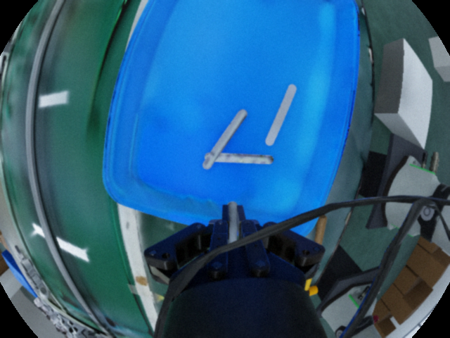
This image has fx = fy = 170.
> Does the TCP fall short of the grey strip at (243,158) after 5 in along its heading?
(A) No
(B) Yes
(A)
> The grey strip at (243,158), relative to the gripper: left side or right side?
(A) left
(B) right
(B)
